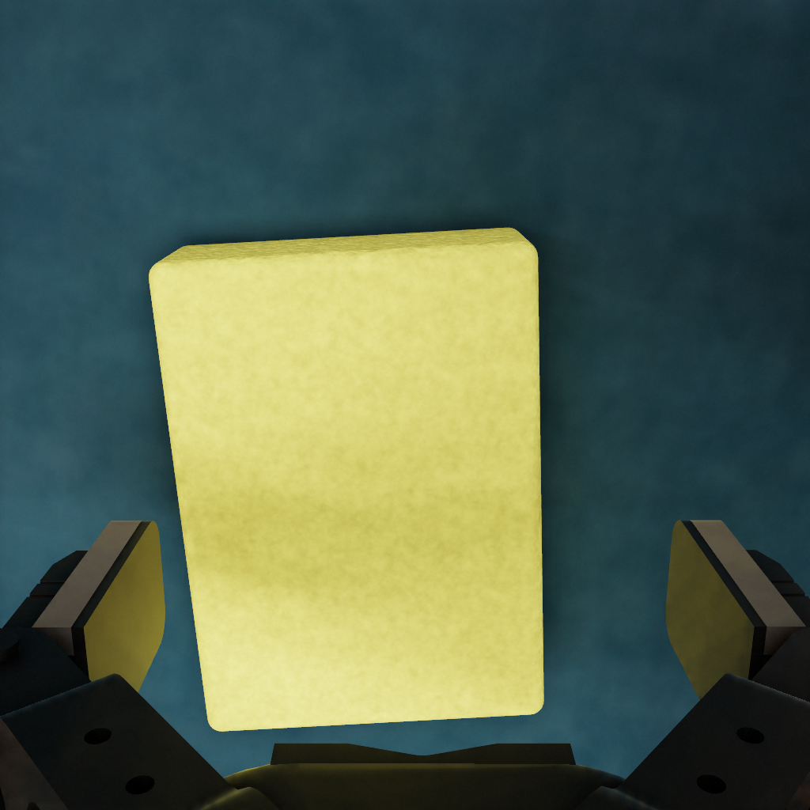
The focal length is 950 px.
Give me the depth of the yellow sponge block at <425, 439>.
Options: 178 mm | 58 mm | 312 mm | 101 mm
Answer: 178 mm
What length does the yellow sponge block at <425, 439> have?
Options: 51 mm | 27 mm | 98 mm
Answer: 98 mm
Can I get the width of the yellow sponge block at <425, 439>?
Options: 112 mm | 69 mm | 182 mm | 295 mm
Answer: 69 mm
